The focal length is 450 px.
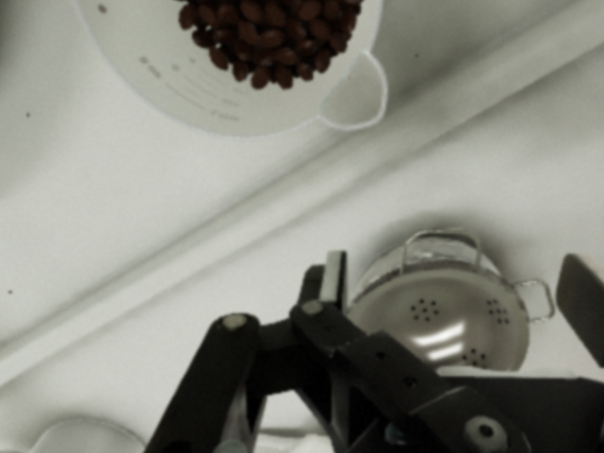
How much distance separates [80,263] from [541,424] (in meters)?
0.265

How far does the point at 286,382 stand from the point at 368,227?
5.69 inches

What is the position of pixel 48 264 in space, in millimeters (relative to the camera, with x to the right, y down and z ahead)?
(-143, 23, 284)

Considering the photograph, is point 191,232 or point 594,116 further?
point 191,232

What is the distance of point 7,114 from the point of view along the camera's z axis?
245 mm

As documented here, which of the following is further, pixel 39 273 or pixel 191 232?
pixel 39 273

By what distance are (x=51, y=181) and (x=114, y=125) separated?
5.0 centimetres

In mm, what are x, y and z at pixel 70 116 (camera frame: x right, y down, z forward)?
(-109, -52, 241)

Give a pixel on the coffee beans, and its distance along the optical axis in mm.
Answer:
(259, 0), 179 mm

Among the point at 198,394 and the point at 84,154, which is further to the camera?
the point at 84,154

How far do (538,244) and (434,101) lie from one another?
0.110 m

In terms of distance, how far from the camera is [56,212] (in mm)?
267

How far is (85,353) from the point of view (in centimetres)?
31.9

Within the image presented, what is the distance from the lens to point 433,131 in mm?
188

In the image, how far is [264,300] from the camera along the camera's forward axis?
11.02 inches

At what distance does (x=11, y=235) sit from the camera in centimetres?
27.8

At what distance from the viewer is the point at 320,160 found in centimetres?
21.6

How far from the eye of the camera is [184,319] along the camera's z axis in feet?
0.967
